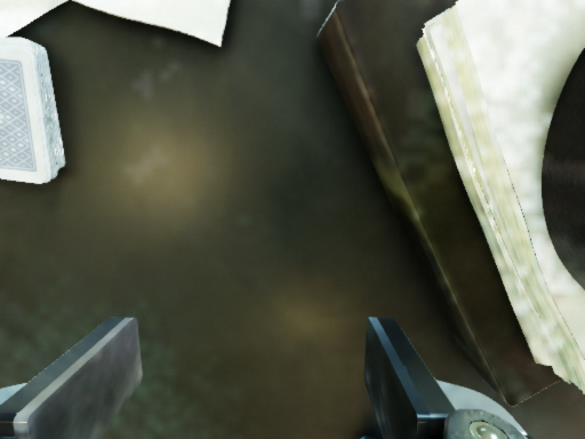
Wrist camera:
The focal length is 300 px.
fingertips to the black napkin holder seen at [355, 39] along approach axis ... 0.04 metres
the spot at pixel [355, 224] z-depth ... 0.18 metres
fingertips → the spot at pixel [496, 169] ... 0.11 metres
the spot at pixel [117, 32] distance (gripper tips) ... 0.16 metres
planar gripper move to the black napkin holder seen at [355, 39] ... 0.04 metres to the right, 0.10 metres up
